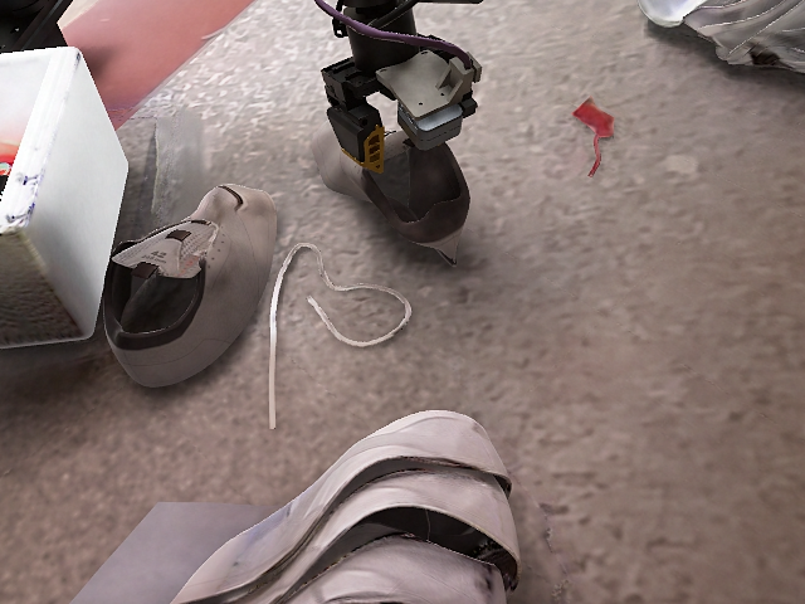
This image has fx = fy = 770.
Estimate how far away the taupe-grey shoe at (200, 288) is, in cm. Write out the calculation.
True span ≈ 12.7 cm
Edge pixels: (164, 226), (232, 343)
Apparent span = √((232 − 164)² + (343 − 226)²) = 135 px
Distance = focal length × true span ÷ apparent span = 770 × 12.7 ÷ 135 = 72.4 cm
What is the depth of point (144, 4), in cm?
109.6
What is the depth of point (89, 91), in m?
0.77
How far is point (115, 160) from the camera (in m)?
0.82
